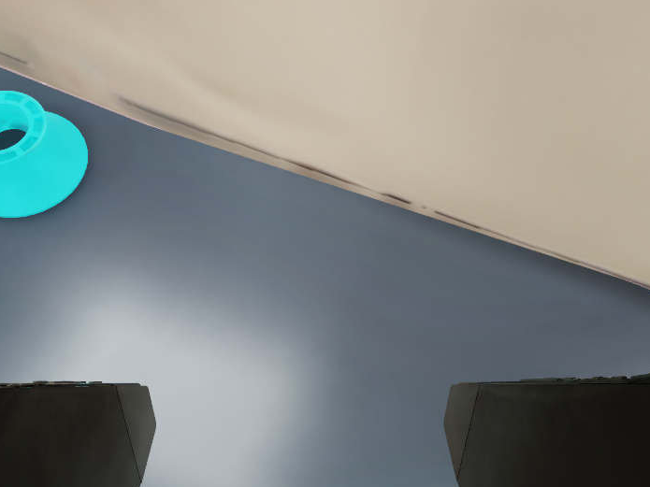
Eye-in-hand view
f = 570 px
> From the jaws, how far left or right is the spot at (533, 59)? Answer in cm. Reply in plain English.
With respect to the gripper tips, the lateral displacement of the spot at (533, 59) is 7.8 cm right.
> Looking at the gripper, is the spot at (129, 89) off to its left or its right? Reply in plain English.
In this image, the spot at (129, 89) sits on the gripper's left.
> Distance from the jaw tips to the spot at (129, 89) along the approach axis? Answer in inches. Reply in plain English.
The axial distance from the jaws to the spot at (129, 89) is 8.8 in.
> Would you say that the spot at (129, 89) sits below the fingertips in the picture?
No.
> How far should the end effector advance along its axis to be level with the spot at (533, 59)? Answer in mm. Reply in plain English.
Measured along the approach axis, the fingertips are short of the spot at (533, 59) by 122 mm.
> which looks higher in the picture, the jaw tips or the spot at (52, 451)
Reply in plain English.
In the picture, the jaw tips appear higher than the spot at (52, 451).
